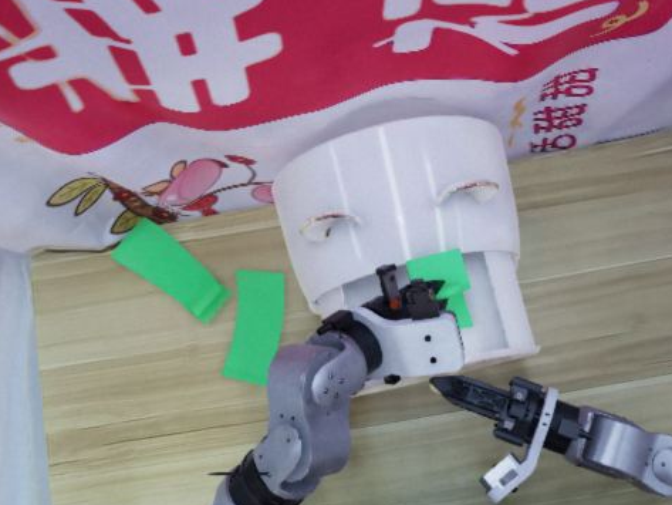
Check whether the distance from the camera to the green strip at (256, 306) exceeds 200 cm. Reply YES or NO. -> NO
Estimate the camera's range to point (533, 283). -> ~107.6 cm
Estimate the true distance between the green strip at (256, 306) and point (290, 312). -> ~4.4 cm
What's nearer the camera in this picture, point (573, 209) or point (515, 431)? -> point (515, 431)
